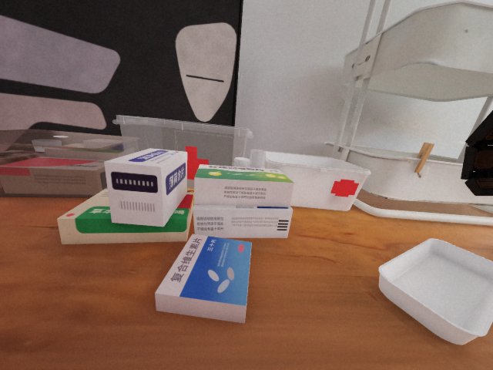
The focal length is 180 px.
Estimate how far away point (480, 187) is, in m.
0.23
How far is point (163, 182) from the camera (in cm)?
20.3
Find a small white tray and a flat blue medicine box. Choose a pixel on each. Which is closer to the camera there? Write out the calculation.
Small white tray: pixel (441, 301), depth ≈ 19.6 cm
Flat blue medicine box: pixel (204, 285), depth ≈ 16.1 cm
Depths: 16.1 < 19.6
Answer: flat blue medicine box
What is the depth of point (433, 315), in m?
0.16
